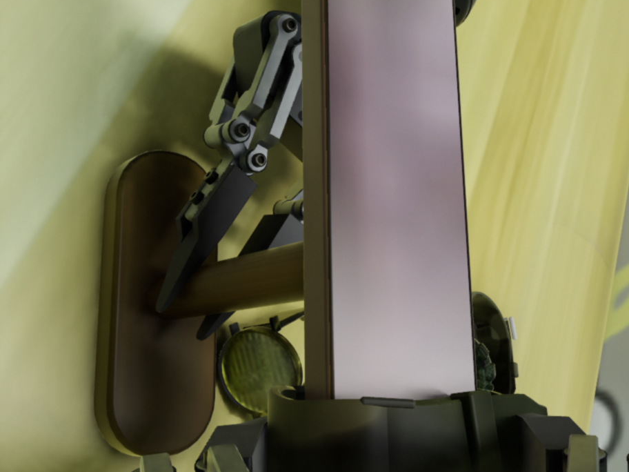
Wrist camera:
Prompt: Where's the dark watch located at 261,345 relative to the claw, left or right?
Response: left

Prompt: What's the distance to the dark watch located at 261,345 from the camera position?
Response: about 31.2 cm

